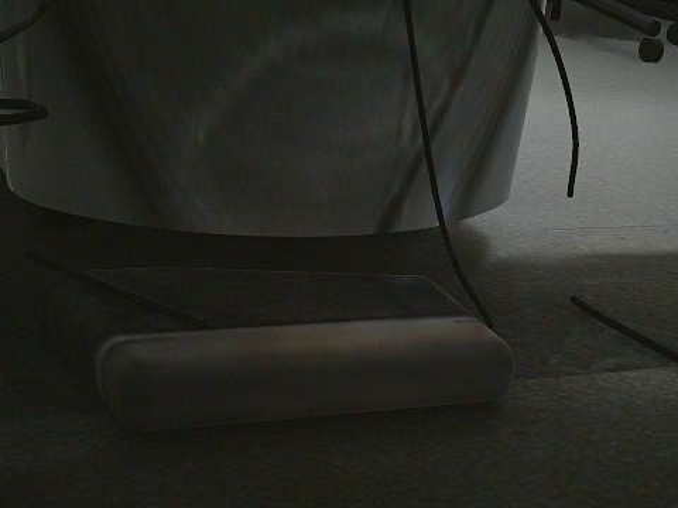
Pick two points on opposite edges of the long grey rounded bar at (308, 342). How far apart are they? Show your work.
True size ≈ 33.0 cm
Edges: (63, 352), (496, 335)
Apparent size = sqrt((496 - 63)^2 + (352 - 335)^2) = 433 px
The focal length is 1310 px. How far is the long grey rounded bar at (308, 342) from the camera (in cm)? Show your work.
Depth = focal length * true size / apparent size = 1310 * 33.0 / 433 = 99.8 cm
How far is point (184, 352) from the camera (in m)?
0.935
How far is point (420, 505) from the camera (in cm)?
86.8
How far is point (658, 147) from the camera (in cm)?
205.5
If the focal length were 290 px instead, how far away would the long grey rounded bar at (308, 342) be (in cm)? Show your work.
Depth = focal length * true size / apparent size = 290 * 33.0 / 433 = 22.1 cm
